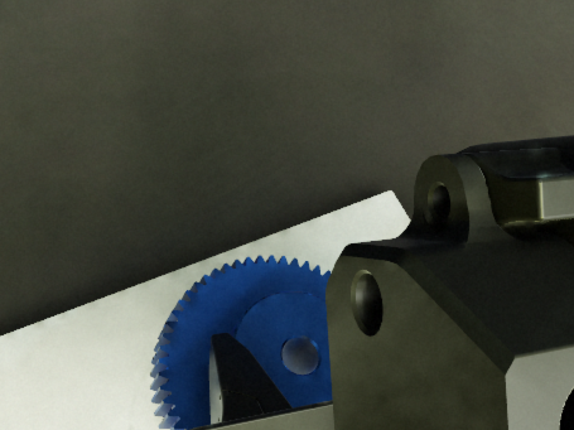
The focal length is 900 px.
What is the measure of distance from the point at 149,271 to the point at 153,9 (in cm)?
10.3

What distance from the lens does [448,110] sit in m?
0.350

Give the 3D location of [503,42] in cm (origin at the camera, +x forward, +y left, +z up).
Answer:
(38.0, -9.3, 7.4)

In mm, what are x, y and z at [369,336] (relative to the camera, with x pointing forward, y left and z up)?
(85, -8, -12)

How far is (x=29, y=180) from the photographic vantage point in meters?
0.277

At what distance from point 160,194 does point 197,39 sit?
6.7 cm

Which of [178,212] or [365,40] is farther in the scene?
[365,40]

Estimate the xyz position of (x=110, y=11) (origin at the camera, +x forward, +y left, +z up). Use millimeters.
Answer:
(318, 61, 71)

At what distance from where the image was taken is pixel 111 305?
0.852 ft

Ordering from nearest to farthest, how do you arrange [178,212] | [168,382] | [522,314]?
[522,314], [168,382], [178,212]

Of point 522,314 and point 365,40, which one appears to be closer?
point 522,314

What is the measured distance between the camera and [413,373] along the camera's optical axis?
3.09 inches

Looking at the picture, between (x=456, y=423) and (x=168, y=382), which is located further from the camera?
(x=168, y=382)

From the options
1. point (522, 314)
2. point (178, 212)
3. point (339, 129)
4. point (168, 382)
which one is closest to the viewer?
point (522, 314)

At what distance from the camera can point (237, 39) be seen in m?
0.331

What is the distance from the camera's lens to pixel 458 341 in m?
0.072

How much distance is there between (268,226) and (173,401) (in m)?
0.100

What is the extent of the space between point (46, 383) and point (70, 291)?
0.101ft

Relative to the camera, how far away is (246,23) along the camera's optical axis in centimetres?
33.7

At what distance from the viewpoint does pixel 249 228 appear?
294 mm

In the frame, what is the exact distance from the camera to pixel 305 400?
20.6 centimetres

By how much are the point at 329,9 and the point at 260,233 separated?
10.9 centimetres

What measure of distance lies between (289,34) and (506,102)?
0.309ft
